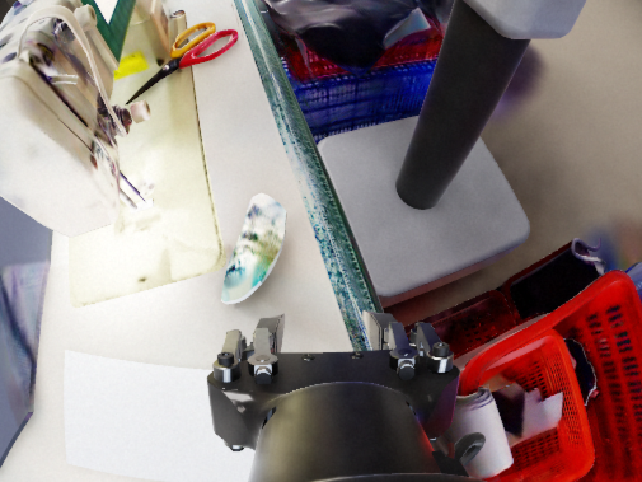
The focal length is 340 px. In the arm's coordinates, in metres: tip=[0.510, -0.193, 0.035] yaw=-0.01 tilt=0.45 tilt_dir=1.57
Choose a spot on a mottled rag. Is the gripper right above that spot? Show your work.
Mottled rag: pixel (267, 237)
Going straight down, the gripper lands at: (322, 326)
Offset right in the image ≈ -0.043 m
Offset up in the image ≈ 0.070 m
Image right, in the arm's axes = (cos(yaw), sin(yaw)) = (cos(-0.01), sin(-0.01)) = (1.000, -0.010)
Image up, in the arm's axes = (-sin(yaw), cos(yaw)) = (0.010, 1.000)
Move = offset right × image right + offset up × image up = -0.043 × (1.000, -0.010) + 0.070 × (0.010, 1.000) = (-0.042, 0.070) m
Target = tip + move = (0.510, -0.193) + (-0.042, 0.070) = (0.468, -0.123) m
Distance to move = √((-0.042)² + 0.070²) = 0.082 m
Lined up (within 0.02 m)? 0.082 ≥ 0.02, so no
